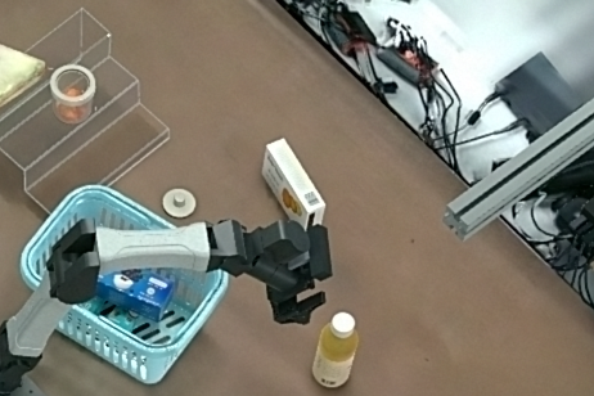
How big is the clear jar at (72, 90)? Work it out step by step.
Actual span: about 10.9 cm
Endpoints: (72, 64), (72, 125)
Span in pixels = 125 - 64 = 61 px
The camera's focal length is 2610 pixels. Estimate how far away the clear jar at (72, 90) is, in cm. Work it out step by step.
Depth = focal length * actual span / span in pixels = 2610 * 10.9 / 61 = 466.4 cm
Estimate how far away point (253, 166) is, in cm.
479.8
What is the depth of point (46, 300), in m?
4.256
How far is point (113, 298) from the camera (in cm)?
458.3
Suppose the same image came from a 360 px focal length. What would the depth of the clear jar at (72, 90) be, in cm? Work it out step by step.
Depth = focal length * actual span / span in pixels = 360 * 10.9 / 61 = 64.3 cm
